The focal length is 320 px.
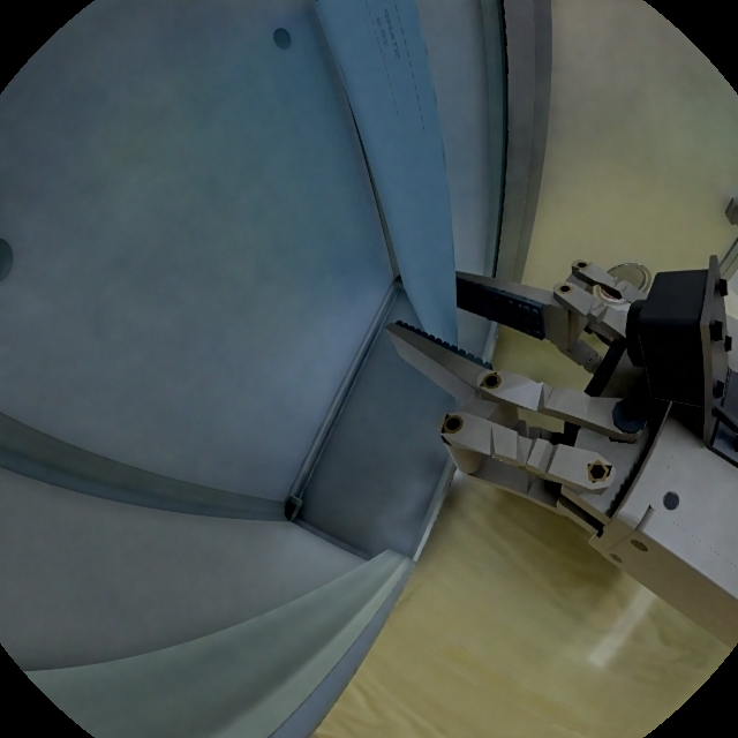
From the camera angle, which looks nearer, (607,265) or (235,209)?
(235,209)

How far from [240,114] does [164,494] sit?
0.453 ft

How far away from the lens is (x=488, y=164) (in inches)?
5.36

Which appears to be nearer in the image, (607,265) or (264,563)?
(264,563)

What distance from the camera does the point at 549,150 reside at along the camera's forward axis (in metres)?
0.10

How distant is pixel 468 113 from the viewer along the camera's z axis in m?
0.11

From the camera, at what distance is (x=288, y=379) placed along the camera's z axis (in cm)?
15.7

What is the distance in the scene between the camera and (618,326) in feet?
0.27

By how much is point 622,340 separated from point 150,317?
0.15 metres

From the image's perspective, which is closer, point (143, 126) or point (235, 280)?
point (143, 126)

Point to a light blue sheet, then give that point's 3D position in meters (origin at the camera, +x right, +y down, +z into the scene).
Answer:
(394, 130), at (0.008, -0.077, 0.082)

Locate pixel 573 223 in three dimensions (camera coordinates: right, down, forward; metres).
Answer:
(0.106, -0.075, 0.128)

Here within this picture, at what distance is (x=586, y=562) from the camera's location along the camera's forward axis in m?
0.15

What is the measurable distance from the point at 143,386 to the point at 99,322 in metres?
0.03

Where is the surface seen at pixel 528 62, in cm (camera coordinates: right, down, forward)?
(5.7, -10.9, 6.4)

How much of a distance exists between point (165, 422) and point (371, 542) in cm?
13.8

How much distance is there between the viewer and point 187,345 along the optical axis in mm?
95

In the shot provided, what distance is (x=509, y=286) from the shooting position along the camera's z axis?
0.12 metres
